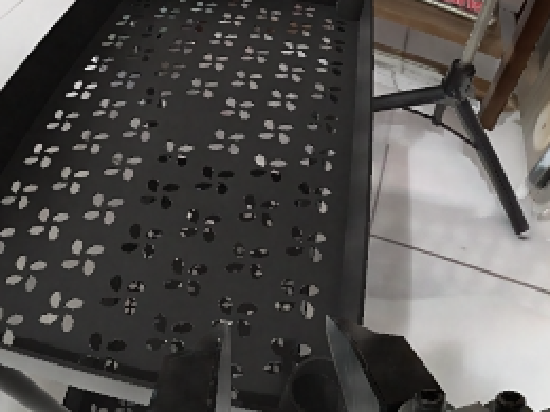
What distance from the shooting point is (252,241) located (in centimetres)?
22.1

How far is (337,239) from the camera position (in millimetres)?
226

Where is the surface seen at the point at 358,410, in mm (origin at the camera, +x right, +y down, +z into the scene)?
(18, 43, 94)

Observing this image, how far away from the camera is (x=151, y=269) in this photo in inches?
8.19

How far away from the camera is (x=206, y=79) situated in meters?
0.29

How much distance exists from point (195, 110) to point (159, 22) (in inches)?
4.20

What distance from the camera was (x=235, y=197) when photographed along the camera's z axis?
23.6cm

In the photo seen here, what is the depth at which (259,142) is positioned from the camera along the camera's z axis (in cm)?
26.1

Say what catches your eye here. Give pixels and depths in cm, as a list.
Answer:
- tripod stand [455,96]: 61.3 cm

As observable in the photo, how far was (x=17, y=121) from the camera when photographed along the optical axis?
0.800 feet

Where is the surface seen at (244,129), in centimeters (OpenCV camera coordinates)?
(-1.7, -4.2, 26.6)

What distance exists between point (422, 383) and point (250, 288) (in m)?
0.13

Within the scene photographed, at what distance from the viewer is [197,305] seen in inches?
7.85

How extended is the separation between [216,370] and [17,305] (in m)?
0.14
